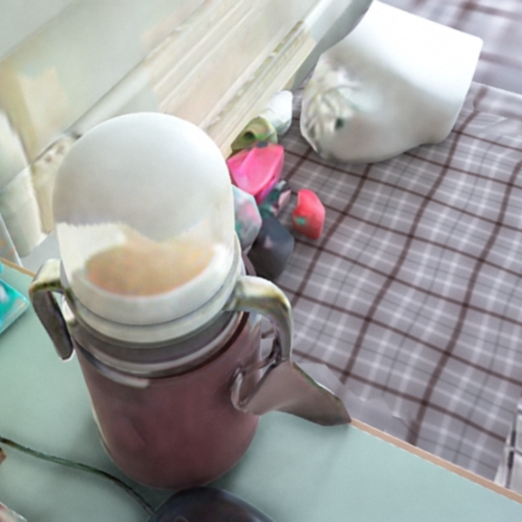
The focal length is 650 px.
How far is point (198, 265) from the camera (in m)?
0.225
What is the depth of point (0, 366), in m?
0.377
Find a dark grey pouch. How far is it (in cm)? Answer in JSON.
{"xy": [270, 256], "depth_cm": 65.3}
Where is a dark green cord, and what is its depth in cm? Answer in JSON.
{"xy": [62, 460], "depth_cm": 33.3}
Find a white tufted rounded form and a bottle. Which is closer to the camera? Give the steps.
White tufted rounded form: at (371, 107), depth ≈ 72.7 cm
Bottle: at (207, 384), depth ≈ 25.6 cm
Comparison: 25.6 < 72.7
Closer: bottle
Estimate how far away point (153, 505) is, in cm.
32.4
